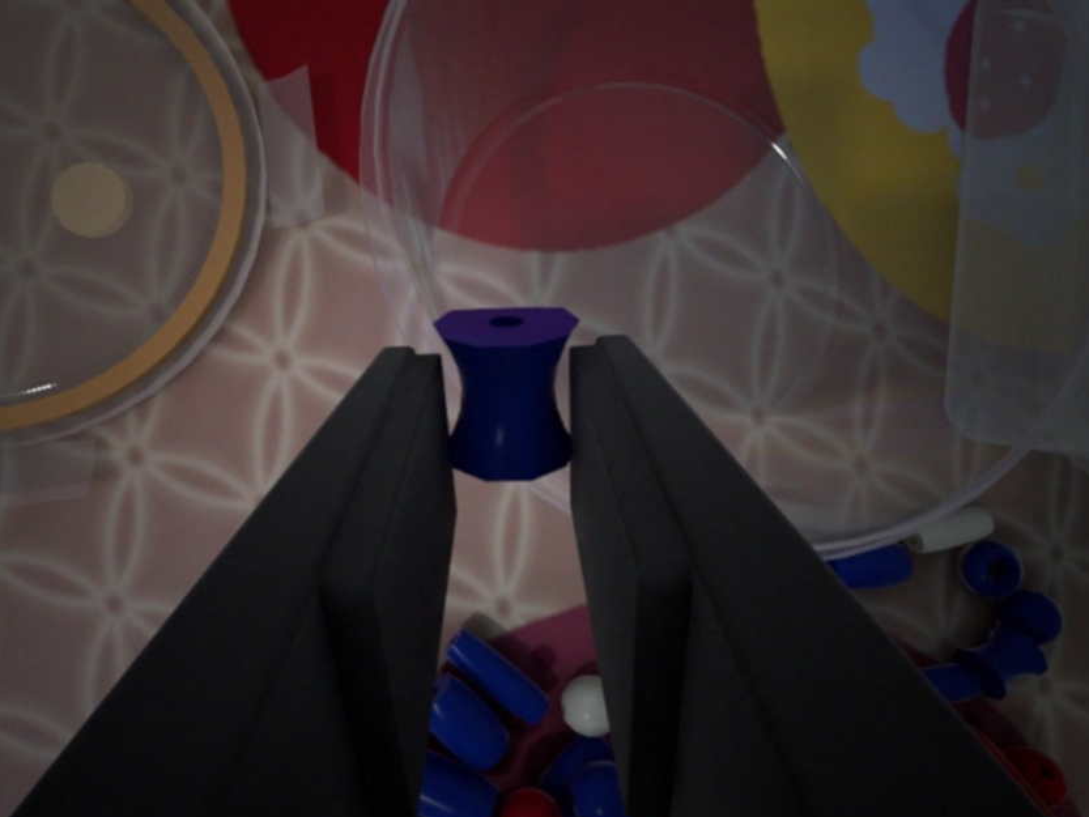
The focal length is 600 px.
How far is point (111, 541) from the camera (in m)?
0.169
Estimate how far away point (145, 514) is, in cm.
17.0
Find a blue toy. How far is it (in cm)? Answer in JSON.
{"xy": [486, 434], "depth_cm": 6.6}
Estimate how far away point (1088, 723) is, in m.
0.192
